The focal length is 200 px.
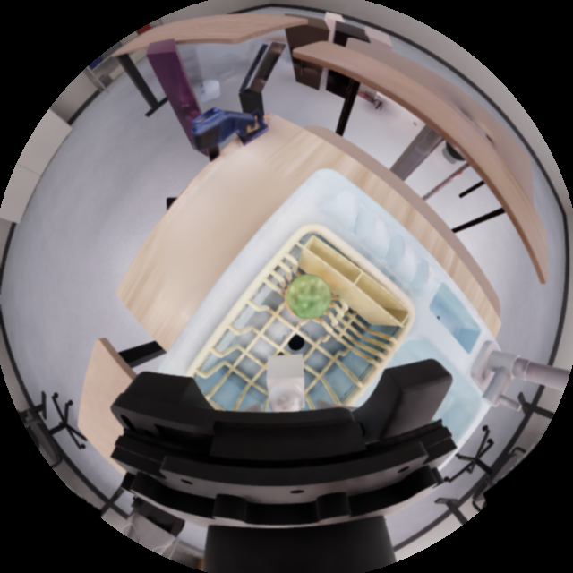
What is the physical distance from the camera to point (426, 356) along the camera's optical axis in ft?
0.620

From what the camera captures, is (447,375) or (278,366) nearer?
(447,375)

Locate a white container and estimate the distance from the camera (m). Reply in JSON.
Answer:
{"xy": [286, 399], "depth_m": 0.126}

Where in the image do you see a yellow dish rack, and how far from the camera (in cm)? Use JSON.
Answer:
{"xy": [388, 297], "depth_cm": 16.3}

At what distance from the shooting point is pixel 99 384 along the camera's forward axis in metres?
0.265

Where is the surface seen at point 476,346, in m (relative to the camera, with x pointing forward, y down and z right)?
(0.159, 0.070, 0.223)

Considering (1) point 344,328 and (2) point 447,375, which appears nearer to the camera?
(2) point 447,375

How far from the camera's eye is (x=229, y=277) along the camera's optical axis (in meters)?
0.163

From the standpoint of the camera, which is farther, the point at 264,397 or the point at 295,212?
the point at 264,397

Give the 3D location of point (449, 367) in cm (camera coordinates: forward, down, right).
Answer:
(16.8, 9.2, 18.6)

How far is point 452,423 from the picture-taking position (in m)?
0.181

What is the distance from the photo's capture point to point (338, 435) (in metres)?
0.031

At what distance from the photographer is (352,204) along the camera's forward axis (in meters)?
0.146

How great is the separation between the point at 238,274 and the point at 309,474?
0.498 ft

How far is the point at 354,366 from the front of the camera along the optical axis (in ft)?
0.595

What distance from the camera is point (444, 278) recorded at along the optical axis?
0.535 ft

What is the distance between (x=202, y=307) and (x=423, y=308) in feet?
0.654

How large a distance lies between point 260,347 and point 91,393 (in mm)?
447

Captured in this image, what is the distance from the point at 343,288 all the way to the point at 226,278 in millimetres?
99
